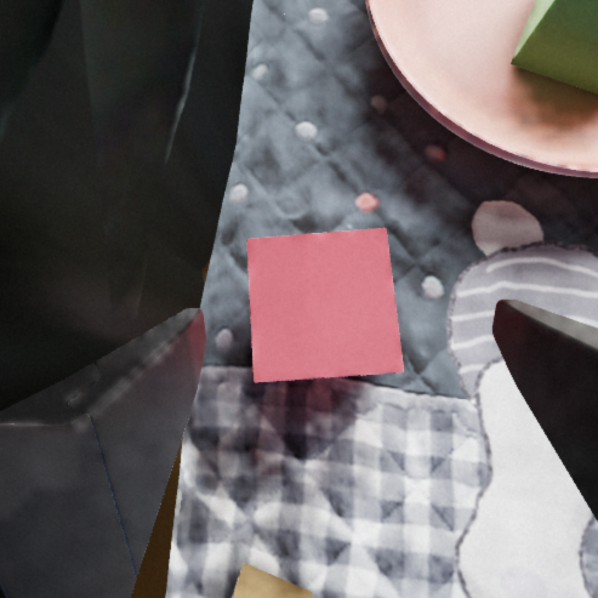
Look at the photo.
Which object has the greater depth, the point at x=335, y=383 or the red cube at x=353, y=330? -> the point at x=335, y=383
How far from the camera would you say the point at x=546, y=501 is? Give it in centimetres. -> approximately 18.1 centimetres
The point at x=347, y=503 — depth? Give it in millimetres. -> approximately 181 millimetres
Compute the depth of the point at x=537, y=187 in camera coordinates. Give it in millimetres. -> approximately 198 millimetres
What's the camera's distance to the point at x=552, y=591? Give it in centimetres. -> approximately 17.7 centimetres
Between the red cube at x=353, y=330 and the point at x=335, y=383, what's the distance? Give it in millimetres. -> approximately 54 millimetres
